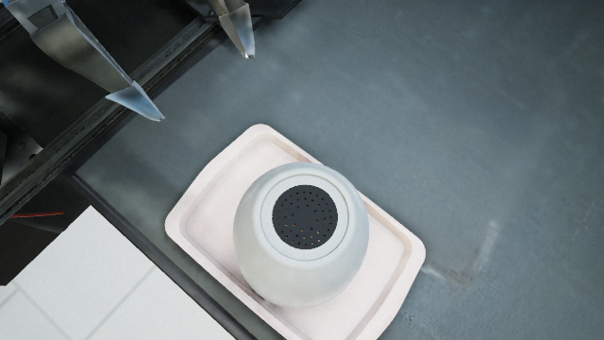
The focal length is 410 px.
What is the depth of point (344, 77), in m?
0.466
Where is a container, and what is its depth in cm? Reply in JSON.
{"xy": [281, 270], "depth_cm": 28.9}
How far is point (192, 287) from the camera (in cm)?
38.6
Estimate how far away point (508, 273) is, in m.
0.402
